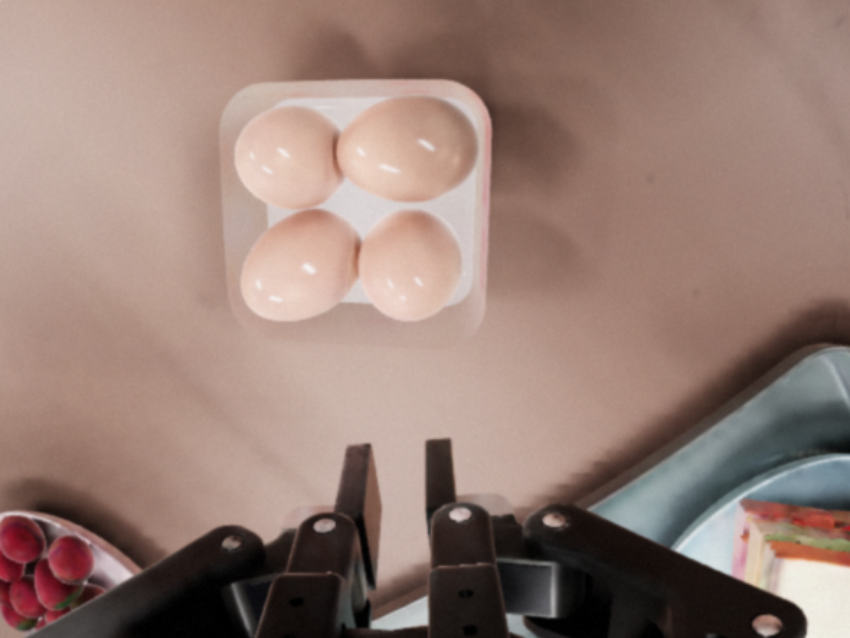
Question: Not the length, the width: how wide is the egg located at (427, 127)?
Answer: 5.0 cm

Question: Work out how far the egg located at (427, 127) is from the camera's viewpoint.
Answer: 19.7 cm

